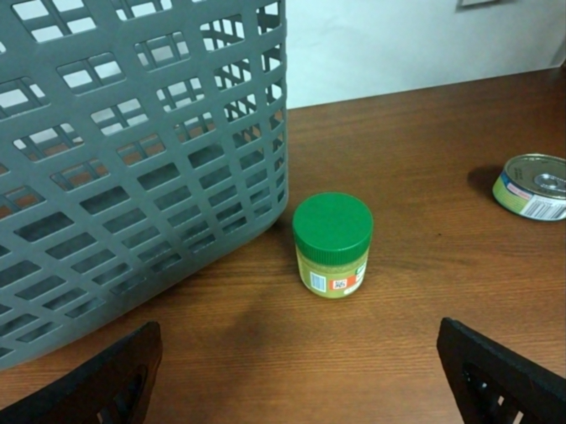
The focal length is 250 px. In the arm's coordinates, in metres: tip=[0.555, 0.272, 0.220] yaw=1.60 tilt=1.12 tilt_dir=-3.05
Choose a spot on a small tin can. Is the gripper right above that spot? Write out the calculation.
Small tin can: at (534, 196)
Spot straight below the gripper: (317, 398)
Offset right in the picture ≈ 0.240 m
Offset up in the picture ≈ 0.161 m
Picture right, in the arm's axes = (cos(yaw), sin(yaw)) = (cos(1.60), sin(1.60)) = (-0.029, 1.000)
Picture up, in the arm's axes = (-sin(yaw), cos(yaw)) = (-1.000, -0.029)
Move = offset right × picture right + offset up × picture up = 0.240 × (-0.029, 1.000) + 0.161 × (-1.000, -0.029) = (-0.168, 0.235) m
New position = tip + move = (0.555, 0.272) + (-0.168, 0.235) = (0.387, 0.507) m
Length of the move = √((-0.168)² + 0.235²) = 0.289 m
Lined up (within 0.02 m)? 0.289 ≥ 0.02, so no
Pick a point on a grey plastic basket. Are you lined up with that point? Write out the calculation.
Grey plastic basket: at (204, 215)
Spot straight below the gripper: (317, 398)
Offset right in the picture ≈ -0.085 m
Offset up in the picture ≈ 0.121 m
Picture right, in the arm's axes = (cos(yaw), sin(yaw)) = (cos(1.60), sin(1.60)) = (-0.029, 1.000)
Picture up, in the arm's axes = (-sin(yaw), cos(yaw)) = (-1.000, -0.029)
Move = offset right × picture right + offset up × picture up = -0.085 × (-0.029, 1.000) + 0.121 × (-1.000, -0.029) = (-0.119, -0.089) m
New position = tip + move = (0.555, 0.272) + (-0.119, -0.089) = (0.436, 0.183) m
Length of the move = √((-0.119)² + (-0.089)²) = 0.149 m
Lined up (within 0.02 m)? 0.149 ≥ 0.02, so no
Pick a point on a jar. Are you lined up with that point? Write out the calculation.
Jar: at (340, 286)
Spot straight below the gripper: (317, 398)
Offset right in the picture ≈ 0.028 m
Offset up in the picture ≈ 0.076 m
Picture right, in the arm's axes = (cos(yaw), sin(yaw)) = (cos(1.60), sin(1.60)) = (-0.029, 1.000)
Picture up, in the arm's axes = (-sin(yaw), cos(yaw)) = (-1.000, -0.029)
Move = offset right × picture right + offset up × picture up = 0.028 × (-0.029, 1.000) + 0.076 × (-1.000, -0.029) = (-0.077, 0.026) m
New position = tip + move = (0.555, 0.272) + (-0.077, 0.026) = (0.478, 0.298) m
Length of the move = √((-0.077)² + 0.026²) = 0.081 m
Lined up (within 0.02 m)? 0.081 ≥ 0.02, so no
